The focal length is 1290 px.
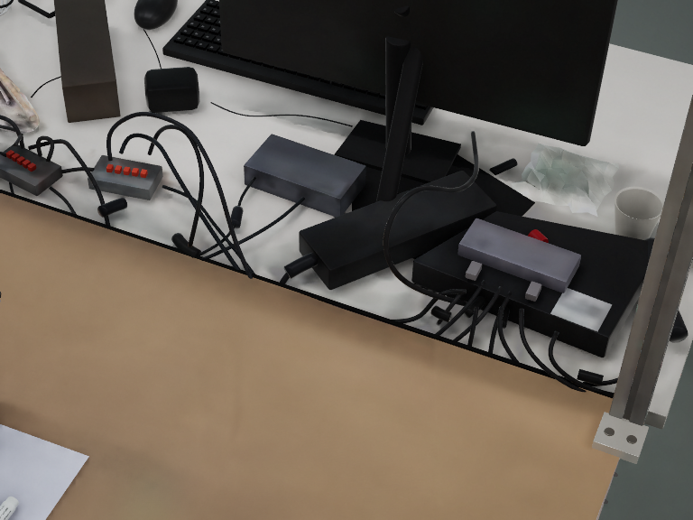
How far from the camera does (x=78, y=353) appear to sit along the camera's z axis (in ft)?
5.05

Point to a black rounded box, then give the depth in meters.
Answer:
[171,92], 1.859 meters

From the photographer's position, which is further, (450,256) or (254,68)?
(254,68)

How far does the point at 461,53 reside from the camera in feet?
5.45

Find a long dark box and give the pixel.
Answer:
[86, 40]

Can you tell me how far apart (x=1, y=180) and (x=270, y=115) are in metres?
0.40

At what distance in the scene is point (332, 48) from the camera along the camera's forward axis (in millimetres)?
1735

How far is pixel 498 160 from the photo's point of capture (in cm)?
182.9

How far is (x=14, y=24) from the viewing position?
6.697 ft

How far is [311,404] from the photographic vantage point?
58.65 inches

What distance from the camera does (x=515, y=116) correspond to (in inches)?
66.61

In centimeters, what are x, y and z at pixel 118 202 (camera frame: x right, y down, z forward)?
(-30.2, -7.6, 170.8)

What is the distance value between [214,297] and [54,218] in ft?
0.86

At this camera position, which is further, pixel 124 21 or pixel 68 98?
pixel 124 21

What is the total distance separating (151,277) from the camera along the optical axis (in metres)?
1.63

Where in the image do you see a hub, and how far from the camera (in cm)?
(25, 174), 175.2 cm

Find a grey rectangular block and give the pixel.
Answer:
(492, 237)

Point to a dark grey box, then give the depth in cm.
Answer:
(311,175), 173.9 cm

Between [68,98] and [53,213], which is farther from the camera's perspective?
[68,98]

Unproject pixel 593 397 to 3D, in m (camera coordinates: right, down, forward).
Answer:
(0.289, 0.161, 1.507)

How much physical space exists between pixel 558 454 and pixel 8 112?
945 millimetres

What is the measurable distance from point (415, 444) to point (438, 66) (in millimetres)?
520
